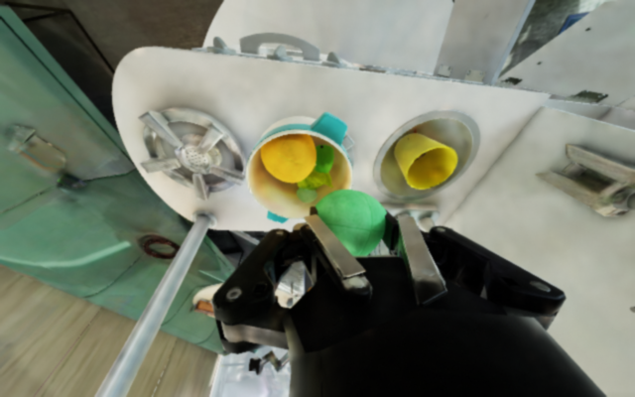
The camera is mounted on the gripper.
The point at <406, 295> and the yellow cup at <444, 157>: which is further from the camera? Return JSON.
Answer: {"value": "yellow cup at <444, 157>"}
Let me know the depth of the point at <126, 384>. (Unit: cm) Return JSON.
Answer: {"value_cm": 19.2}
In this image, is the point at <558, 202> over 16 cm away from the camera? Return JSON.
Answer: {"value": true}
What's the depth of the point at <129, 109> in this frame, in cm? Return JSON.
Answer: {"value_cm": 23.4}
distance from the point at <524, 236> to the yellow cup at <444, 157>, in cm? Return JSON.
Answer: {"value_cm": 15.7}
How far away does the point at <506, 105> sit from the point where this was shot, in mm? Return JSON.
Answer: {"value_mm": 252}
